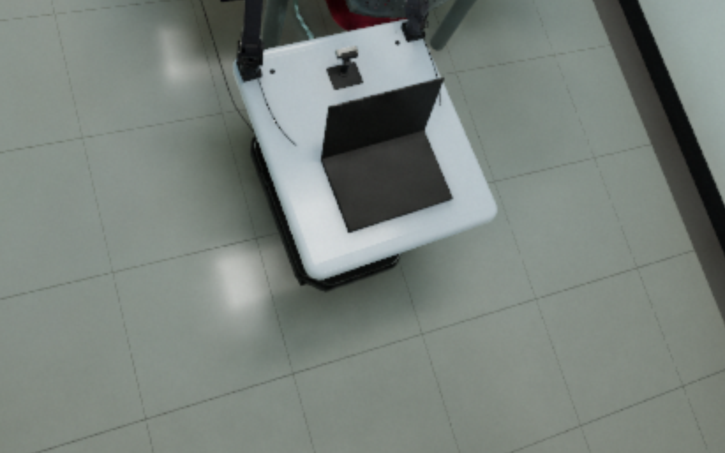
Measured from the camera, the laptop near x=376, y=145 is 1.93 meters away.
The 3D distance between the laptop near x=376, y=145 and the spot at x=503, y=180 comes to 1.18 meters.
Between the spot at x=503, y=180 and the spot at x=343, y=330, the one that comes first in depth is the spot at x=343, y=330.
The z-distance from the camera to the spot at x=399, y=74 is 2.05 meters.
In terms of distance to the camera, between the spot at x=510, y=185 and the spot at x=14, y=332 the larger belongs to the spot at x=510, y=185.
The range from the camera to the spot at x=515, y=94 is 3.06 meters.
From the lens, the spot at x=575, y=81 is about 3.18 meters away.
